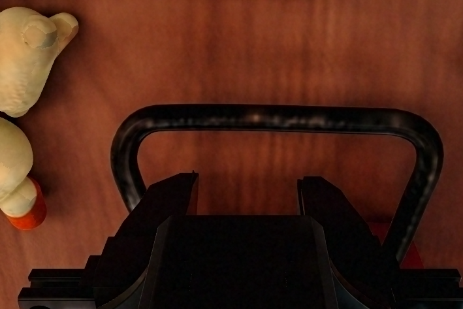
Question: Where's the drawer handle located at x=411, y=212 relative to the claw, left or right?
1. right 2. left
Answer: 1.

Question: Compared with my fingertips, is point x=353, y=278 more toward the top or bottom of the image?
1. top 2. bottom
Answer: 2.

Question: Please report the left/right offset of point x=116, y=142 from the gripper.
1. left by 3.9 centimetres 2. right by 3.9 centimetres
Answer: 1.

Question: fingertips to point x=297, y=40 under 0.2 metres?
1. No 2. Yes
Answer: 2.

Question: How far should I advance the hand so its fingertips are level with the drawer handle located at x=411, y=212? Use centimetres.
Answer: 0.8 centimetres

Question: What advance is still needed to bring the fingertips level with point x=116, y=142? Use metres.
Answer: 0.012 metres

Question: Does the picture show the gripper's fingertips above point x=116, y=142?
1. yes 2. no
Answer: 2.

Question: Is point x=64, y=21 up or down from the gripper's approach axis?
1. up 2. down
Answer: 1.

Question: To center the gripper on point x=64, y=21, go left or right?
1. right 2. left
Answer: 2.

